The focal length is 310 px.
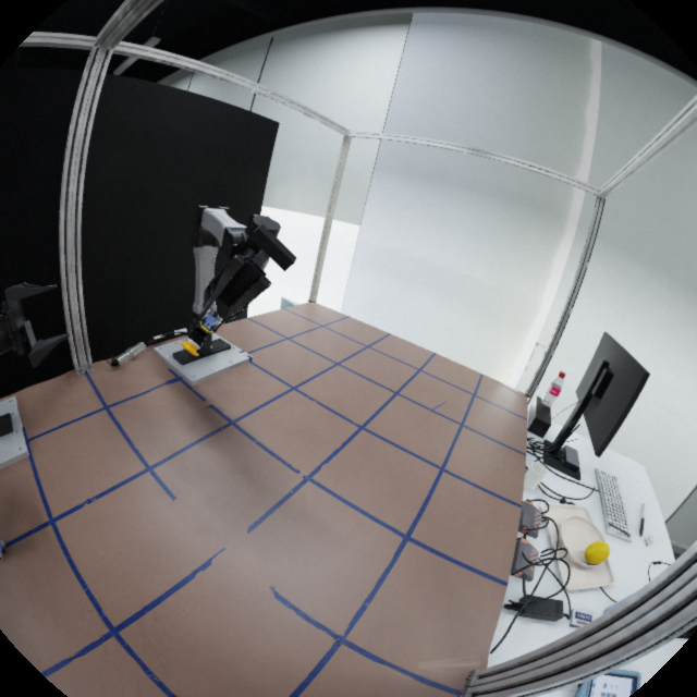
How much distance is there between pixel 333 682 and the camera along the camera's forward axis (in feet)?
0.811

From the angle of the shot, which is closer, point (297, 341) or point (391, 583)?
point (391, 583)

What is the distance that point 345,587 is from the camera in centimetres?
40.3

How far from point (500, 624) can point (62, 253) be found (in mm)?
1321

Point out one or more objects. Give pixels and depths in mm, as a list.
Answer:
- keyboard (608,504): 702 mm
- yellow button (209,319): 471 mm

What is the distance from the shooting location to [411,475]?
68.0 centimetres

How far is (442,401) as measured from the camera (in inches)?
40.16

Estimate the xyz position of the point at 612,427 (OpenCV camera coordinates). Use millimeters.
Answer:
(751, 224, 630)

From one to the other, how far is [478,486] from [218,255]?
1.617 metres

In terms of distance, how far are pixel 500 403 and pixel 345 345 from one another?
2.179 ft

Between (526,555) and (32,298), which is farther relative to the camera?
(32,298)

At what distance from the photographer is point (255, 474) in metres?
0.586

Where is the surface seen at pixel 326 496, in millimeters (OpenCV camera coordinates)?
(-46, 301, 580)

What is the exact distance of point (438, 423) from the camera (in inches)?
35.34

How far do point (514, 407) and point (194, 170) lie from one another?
1.761 m

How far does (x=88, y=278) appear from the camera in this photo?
934 millimetres

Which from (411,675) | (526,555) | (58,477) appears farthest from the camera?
(526,555)

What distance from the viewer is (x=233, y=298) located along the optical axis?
21.33 inches
